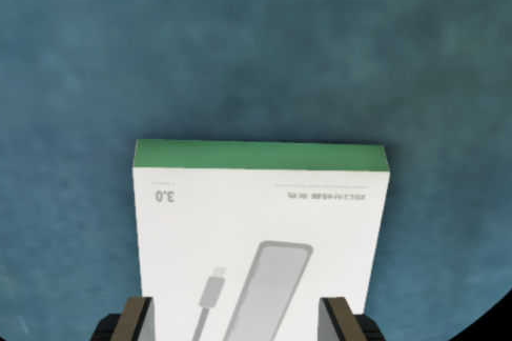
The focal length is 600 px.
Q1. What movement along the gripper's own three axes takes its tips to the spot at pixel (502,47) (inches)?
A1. 4.3 to the right, then 3.1 up, then 3.8 forward

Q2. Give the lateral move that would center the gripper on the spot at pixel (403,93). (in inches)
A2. 2.9 to the right

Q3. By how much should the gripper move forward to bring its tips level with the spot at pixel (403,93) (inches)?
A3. 4.1

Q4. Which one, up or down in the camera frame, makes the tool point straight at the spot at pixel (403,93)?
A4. up

